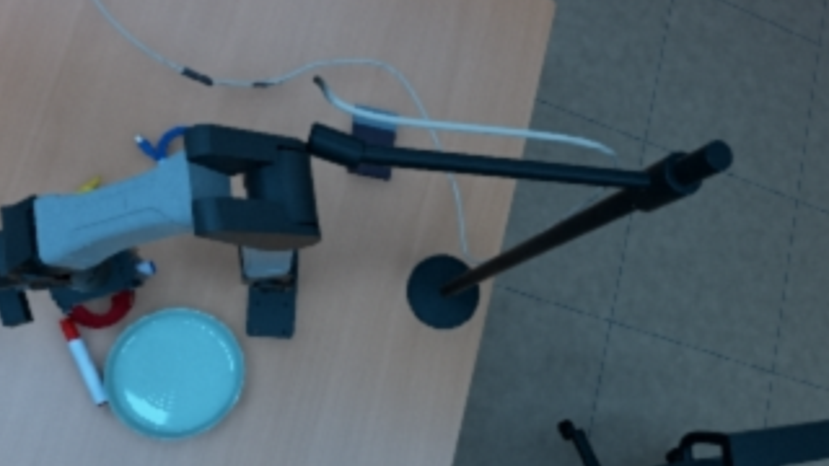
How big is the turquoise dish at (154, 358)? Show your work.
Real size ≈ 18.5 cm
Opposite edges: (124, 424), (222, 326)
Size in the image = √((222 − 124)² + (424 − 326)²) = 139 px
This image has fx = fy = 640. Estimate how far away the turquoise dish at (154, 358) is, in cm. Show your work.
Depth = focal length × real size / size in the image = 640 × 18.5 / 139 = 85.2 cm
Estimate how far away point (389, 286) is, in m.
1.00
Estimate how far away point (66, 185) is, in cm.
89.7
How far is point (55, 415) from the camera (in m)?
0.86
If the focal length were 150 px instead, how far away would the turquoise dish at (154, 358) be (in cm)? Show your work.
Depth = focal length × real size / size in the image = 150 × 18.5 / 139 = 20.0 cm
